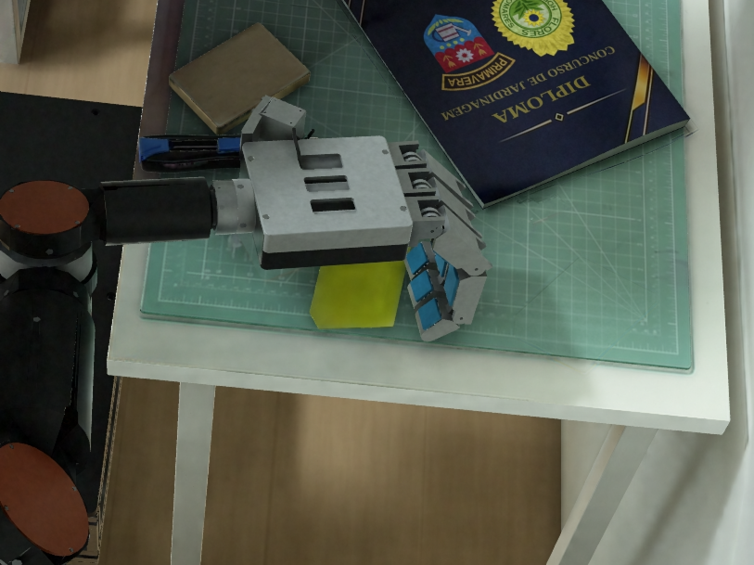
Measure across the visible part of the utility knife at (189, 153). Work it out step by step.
Real span ~ 3.2 cm
Edge pixels: (189, 134), (190, 171)
Span in pixels = sqrt((190 - 189)**2 + (171 - 134)**2) = 37 px
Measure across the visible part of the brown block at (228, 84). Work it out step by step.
Real span ~ 10.4 cm
Edge pixels: (190, 107), (287, 49)
Span in pixels = sqrt((287 - 190)**2 + (107 - 49)**2) = 113 px
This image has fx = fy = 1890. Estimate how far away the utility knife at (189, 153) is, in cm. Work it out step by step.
Distance from the camera = focal length * real span / span in pixels = 1890 * 3.2 / 37 = 163.5 cm
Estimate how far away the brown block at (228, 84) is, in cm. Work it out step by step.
Distance from the camera = focal length * real span / span in pixels = 1890 * 10.4 / 113 = 173.9 cm
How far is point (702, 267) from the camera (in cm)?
163.9
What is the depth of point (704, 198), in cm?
167.7
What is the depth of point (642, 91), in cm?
170.5
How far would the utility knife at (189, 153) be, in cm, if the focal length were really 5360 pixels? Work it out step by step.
Distance from the camera = focal length * real span / span in pixels = 5360 * 3.2 / 37 = 463.6 cm
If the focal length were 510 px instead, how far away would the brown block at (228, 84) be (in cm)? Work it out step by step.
Distance from the camera = focal length * real span / span in pixels = 510 * 10.4 / 113 = 46.9 cm
